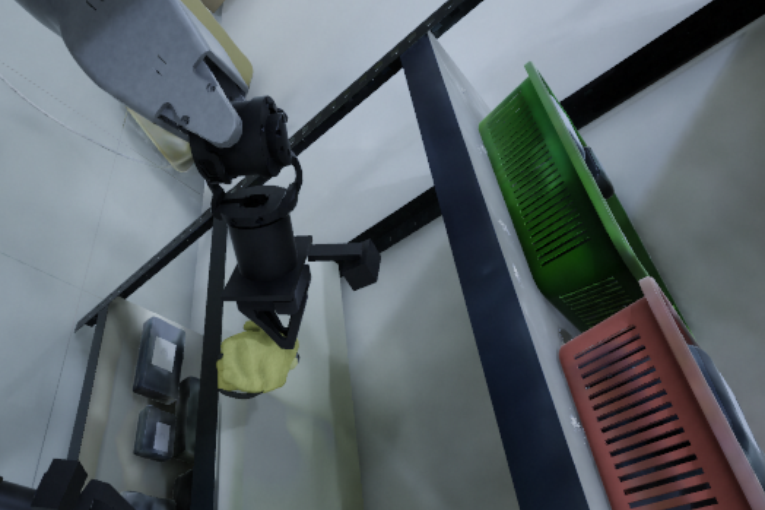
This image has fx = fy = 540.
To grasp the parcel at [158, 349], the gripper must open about 10 cm.
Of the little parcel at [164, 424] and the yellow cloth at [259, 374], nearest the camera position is the yellow cloth.
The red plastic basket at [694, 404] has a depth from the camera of 39 cm.
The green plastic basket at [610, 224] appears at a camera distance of 49 cm.
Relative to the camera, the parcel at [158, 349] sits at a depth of 118 cm.
